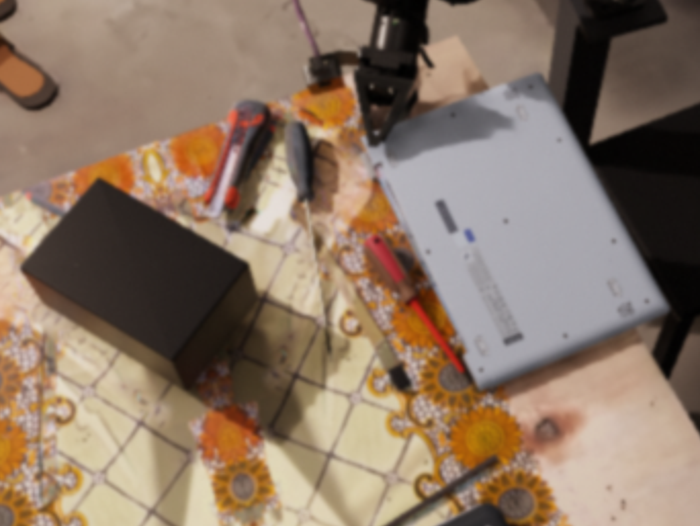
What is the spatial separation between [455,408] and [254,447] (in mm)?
209

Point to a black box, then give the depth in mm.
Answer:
(97, 269), 1228 mm

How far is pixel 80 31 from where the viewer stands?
264.3cm

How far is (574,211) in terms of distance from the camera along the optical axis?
128.7 cm

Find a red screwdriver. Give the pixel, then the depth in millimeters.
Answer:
(375, 244), 1289 millimeters

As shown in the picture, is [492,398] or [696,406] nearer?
[492,398]

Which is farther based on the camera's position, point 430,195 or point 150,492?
point 430,195

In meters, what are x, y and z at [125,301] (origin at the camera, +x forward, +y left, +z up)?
(1.208, 0.224, -0.039)

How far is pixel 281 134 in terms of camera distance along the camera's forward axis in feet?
4.583

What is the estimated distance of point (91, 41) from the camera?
2.628m

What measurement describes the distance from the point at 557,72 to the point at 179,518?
836mm

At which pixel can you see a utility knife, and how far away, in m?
(232,177), 1.351 m

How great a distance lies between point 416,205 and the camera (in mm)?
1293

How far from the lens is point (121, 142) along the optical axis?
249.9 centimetres

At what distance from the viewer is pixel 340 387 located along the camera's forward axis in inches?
48.90

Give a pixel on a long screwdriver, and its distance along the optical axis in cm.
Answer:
[299, 136], 135.6 cm

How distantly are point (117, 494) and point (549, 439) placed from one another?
1.438 ft

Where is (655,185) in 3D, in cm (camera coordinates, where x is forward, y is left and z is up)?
(176.4, -46.0, 11.7)

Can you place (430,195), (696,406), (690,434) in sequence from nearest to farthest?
(690,434), (430,195), (696,406)

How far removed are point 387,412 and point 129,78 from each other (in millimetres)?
1542

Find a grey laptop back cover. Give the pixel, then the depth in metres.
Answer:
[477, 179], 1.304 metres

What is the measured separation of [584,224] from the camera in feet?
4.205
